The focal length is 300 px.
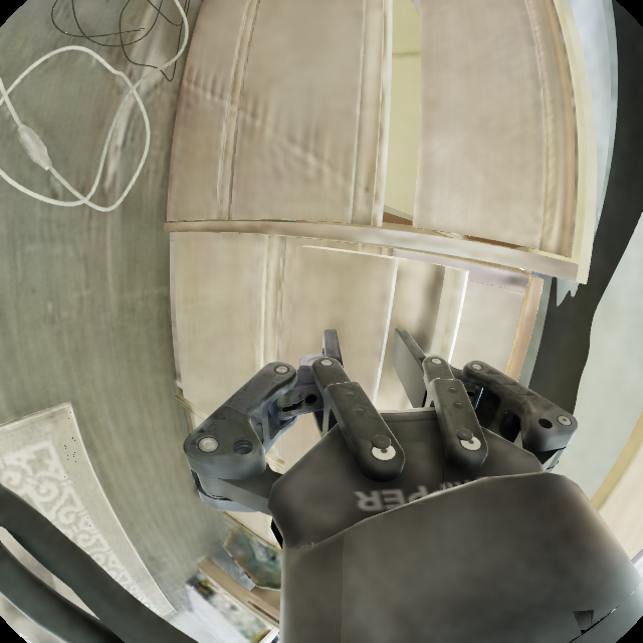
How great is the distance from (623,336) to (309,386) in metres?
0.454

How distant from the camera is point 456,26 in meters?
0.216

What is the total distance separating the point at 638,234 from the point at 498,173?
0.259 m

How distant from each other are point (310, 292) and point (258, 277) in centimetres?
28.4

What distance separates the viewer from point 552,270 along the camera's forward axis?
245 mm

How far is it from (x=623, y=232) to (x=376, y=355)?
0.494 m

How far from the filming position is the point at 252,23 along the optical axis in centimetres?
35.2

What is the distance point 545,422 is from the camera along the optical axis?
8.3 cm

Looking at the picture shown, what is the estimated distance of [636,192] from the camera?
0.234 metres

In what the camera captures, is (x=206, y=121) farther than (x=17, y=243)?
Yes

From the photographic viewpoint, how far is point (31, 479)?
14.00 inches

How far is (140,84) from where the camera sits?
0.405 metres

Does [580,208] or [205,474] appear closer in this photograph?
[205,474]

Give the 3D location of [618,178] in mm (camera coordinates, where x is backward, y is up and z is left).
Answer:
(-290, 245, -509)

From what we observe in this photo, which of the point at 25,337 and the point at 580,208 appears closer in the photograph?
the point at 580,208

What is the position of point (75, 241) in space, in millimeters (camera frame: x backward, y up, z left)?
(-417, 150, 461)

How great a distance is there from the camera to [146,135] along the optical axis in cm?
47.0
